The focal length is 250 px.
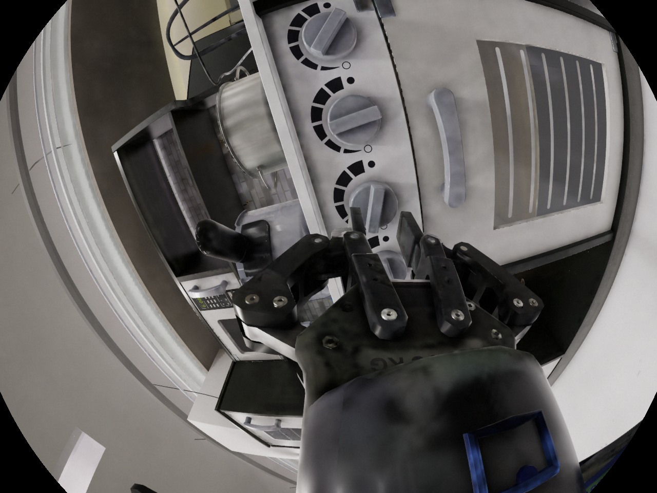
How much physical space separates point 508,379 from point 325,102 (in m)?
0.198

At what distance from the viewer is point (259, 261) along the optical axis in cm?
23.3

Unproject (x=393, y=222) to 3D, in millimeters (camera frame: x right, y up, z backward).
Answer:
(59, 22, -218)

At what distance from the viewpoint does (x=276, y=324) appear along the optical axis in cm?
8.2

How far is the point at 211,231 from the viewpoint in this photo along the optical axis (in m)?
0.174

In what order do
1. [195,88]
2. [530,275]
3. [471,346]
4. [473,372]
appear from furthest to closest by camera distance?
1. [195,88]
2. [530,275]
3. [471,346]
4. [473,372]

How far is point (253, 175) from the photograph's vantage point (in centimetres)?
24.5

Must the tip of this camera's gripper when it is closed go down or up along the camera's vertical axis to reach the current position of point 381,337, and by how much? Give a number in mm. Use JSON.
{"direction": "down", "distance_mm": 45}

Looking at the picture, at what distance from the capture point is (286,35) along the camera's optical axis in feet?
0.468

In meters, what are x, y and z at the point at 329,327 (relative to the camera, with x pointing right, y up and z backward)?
(0.000, -0.026, -0.078)

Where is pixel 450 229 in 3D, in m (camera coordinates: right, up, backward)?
(0.120, 0.017, -0.221)

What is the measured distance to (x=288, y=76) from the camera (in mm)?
161

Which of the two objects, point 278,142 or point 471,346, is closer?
point 471,346

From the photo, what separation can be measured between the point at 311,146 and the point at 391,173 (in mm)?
70

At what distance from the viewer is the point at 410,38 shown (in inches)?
5.46

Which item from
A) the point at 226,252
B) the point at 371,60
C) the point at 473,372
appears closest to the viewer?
the point at 473,372

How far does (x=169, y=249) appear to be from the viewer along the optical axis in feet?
1.488

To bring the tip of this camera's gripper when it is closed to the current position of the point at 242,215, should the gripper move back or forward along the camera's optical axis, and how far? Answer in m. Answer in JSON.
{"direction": "forward", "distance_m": 0.099}

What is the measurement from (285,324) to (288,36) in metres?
0.202

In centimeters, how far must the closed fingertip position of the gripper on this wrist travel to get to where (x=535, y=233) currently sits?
21.1

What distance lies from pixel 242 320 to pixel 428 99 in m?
0.194

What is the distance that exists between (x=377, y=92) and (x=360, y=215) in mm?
103

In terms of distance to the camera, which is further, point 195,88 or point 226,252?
point 195,88

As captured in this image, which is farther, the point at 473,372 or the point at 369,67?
the point at 369,67

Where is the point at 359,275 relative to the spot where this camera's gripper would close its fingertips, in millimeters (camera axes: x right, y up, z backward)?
(-23, -28, 76)

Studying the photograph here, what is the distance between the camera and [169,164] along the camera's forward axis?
0.463 m

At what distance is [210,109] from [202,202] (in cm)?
20.6
